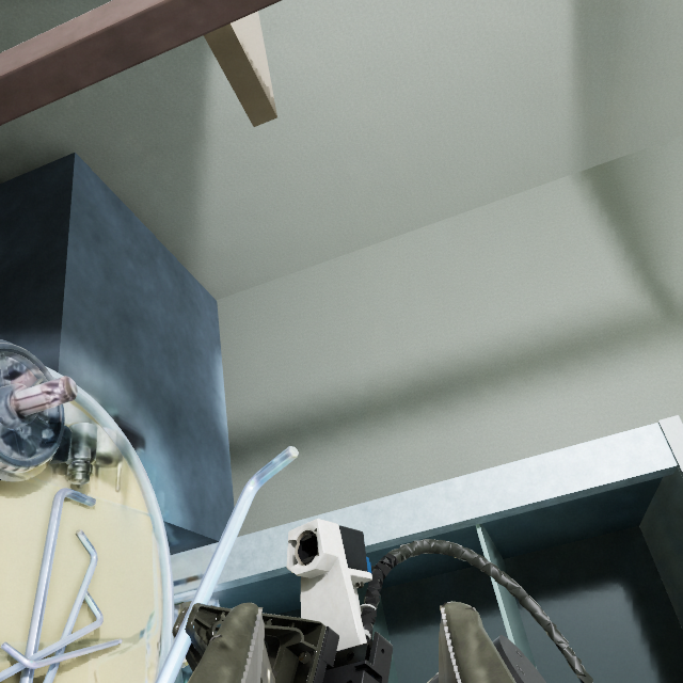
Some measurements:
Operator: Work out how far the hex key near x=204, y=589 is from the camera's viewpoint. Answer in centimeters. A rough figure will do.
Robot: It's about 32cm away.
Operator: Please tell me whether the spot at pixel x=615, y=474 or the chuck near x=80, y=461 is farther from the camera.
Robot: I'd go with the spot at pixel x=615, y=474.
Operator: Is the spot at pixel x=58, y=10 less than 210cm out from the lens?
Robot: Yes.
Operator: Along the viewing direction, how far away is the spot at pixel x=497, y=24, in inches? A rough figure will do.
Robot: 48in or so.
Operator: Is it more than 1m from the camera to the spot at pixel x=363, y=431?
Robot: Yes.
